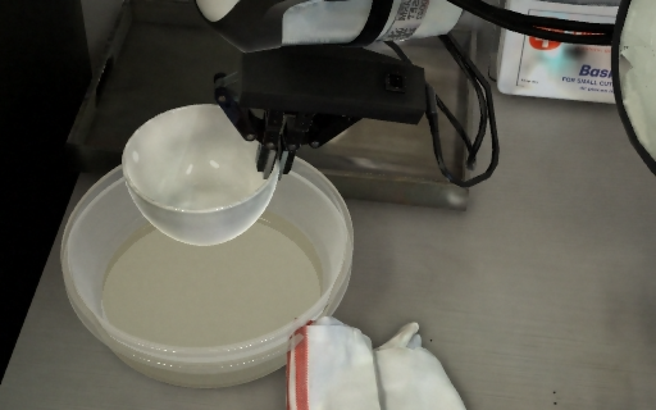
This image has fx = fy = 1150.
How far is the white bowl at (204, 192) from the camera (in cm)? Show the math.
Physical size ≈ 13.2 cm
Edges: (139, 127), (254, 222)
Apparent size = √((254 − 139)² + (222 − 127)²) = 149 px
Distance = focal length × physical size ÷ apparent size = 1150 × 13.2 ÷ 149 = 101.9 cm
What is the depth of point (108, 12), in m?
1.394
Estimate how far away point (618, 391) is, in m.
1.018
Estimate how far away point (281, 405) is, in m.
0.998
